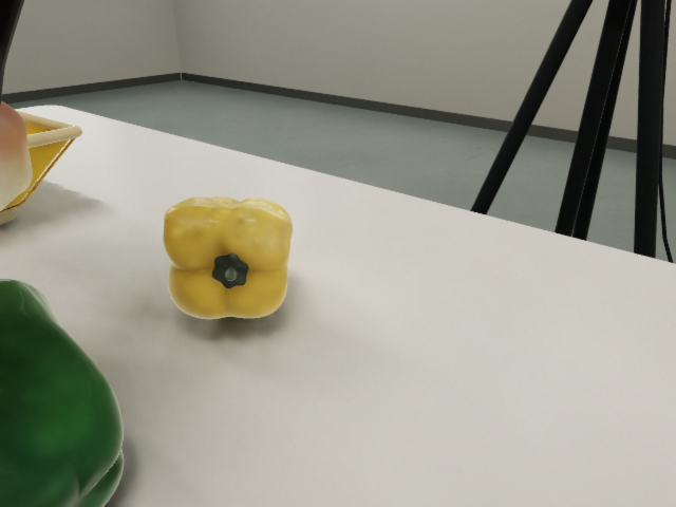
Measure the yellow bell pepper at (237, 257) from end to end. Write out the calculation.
Actual span ~ 5.7 cm
Opposite edges: (169, 257), (289, 257)
Span in the image = 289 - 169 = 120 px
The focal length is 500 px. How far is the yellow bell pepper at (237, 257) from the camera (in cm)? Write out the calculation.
Distance = focal length * actual span / span in the image = 500 * 5.7 / 120 = 23.8 cm
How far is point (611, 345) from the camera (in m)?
0.266
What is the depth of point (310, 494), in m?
0.185
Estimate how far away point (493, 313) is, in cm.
29.3
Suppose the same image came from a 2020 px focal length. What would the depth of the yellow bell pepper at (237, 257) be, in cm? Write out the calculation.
Distance = focal length * actual span / span in the image = 2020 * 5.7 / 120 = 96.0 cm
